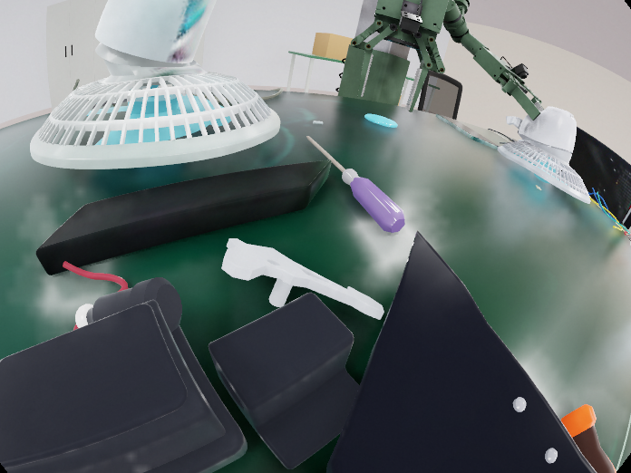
Operator: Which of the two, the spot at (33, 148) or the white fan at (540, 141), is further from the camera?
Robot: white fan at (540, 141)
Operator: The black bar at (117, 218) and the dark rectangular block at (315, 406): which of them is farther from the lens?
Robot: black bar
Operator: closer to camera: the spot at (574, 177) or the white plastic bracket at (253, 265)?
Robot: white plastic bracket at (253, 265)
Operator: Tell me the distance from the camera to the purple handled screwdriver at (395, 217). Answer in centimeters. Round it. Leave out the unit.
Robot: 14
Operator: So how far away from us is the spot at (449, 455) in this picture in centimeters? Round it. Leave out the unit.
Robot: 4
